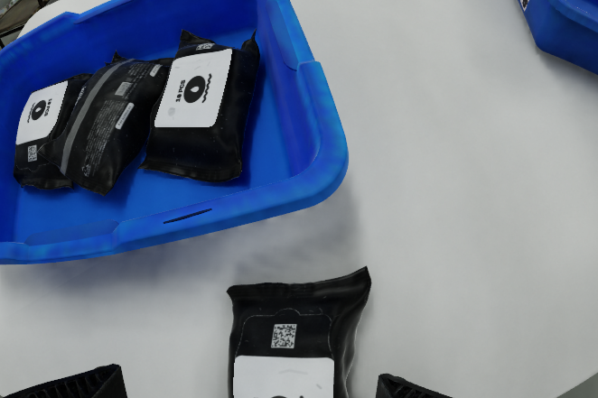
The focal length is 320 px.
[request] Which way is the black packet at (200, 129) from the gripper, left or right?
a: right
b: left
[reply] b: left
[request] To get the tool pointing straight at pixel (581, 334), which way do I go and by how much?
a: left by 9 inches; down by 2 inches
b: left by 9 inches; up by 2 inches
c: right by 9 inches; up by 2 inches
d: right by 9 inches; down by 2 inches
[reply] d: right by 9 inches; down by 2 inches
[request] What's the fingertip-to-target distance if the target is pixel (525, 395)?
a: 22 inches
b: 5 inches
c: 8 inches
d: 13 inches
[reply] c: 8 inches
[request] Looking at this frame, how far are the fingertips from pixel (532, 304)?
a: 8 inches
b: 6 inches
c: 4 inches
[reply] a: 8 inches
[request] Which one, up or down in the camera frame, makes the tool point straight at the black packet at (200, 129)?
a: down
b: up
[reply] b: up
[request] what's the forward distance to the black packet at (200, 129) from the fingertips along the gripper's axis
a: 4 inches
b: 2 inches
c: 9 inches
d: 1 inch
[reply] a: 4 inches
